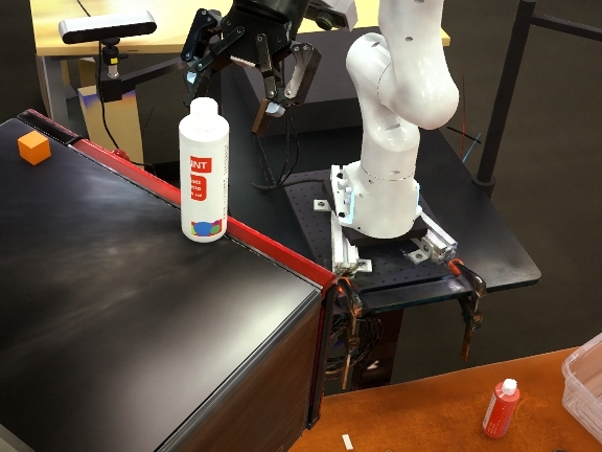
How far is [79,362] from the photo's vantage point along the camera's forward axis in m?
0.781

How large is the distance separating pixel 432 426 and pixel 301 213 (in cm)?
54.7

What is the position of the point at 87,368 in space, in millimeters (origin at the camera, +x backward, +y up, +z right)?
(-776, -133, -199)

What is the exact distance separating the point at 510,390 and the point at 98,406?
1169mm

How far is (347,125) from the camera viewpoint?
216.7cm

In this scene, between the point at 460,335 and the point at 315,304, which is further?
the point at 460,335

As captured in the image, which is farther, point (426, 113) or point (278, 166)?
point (278, 166)

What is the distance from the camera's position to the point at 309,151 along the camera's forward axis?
2083 mm

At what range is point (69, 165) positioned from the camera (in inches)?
38.97

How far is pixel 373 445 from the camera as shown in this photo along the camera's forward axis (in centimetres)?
179.7

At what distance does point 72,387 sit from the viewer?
2.492 feet

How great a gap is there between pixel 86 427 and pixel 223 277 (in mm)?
217

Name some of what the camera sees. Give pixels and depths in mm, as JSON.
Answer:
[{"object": "small orange cube", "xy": [40, 148], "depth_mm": 980}, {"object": "red bottle", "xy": [495, 412], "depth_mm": 1770}, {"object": "white bottle", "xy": [201, 177], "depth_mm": 845}]

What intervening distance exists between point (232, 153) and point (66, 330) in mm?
1283

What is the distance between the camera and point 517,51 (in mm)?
1782

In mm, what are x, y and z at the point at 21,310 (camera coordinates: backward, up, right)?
(-822, -83, -276)

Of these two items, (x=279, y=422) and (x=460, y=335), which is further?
(x=460, y=335)

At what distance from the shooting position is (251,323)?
0.831 metres
